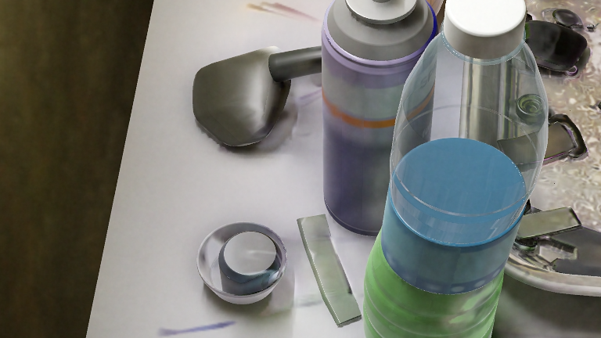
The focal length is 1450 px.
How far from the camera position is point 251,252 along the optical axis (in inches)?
27.11

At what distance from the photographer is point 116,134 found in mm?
1216

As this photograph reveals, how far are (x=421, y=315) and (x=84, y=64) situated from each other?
51.7 cm

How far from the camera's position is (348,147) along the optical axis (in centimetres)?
68.5

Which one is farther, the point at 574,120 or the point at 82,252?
the point at 82,252

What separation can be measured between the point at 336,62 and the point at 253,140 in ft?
0.412

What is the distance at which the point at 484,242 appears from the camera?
58.7 cm

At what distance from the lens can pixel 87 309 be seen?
113.9 cm

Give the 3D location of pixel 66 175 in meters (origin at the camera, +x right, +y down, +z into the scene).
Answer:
(-0.168, 0.005, 1.044)

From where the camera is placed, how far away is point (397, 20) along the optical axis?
2.065 feet

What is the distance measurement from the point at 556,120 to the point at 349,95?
163mm

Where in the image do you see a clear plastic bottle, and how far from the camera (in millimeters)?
(431, 274), 604 millimeters

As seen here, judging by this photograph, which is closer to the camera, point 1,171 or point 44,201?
point 1,171

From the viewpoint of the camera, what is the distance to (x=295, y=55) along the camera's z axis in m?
0.761

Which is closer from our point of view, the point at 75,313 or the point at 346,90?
the point at 346,90

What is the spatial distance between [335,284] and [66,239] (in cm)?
38.7

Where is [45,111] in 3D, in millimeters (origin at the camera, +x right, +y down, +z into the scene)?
(-170, -38, 973)

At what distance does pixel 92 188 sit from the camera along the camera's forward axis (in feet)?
3.718
